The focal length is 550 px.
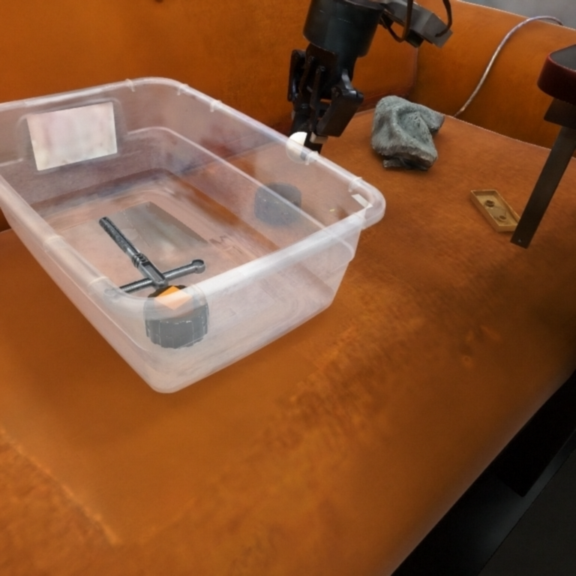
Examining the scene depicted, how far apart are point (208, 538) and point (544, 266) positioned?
522mm

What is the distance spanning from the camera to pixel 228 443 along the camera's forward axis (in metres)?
0.447

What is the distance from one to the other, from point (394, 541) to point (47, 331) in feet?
1.202

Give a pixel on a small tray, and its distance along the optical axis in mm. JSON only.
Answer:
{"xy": [498, 212], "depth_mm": 760}

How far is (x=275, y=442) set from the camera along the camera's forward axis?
0.458 m

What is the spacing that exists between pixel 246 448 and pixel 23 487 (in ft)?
0.545

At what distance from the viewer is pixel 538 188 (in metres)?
0.512

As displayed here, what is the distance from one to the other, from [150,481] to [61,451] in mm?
75

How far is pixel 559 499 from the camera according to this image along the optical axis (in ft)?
3.068

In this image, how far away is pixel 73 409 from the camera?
1.505ft

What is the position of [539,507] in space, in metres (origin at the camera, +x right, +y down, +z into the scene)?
(0.419, 0.365, 0.921)

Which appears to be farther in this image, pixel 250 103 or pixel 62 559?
pixel 250 103

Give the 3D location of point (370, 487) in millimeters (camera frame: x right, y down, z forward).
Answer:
(69, 167, 462)

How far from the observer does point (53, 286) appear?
1.902 feet

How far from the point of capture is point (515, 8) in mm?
1141

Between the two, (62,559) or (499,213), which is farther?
(499,213)

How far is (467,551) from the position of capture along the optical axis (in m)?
0.788
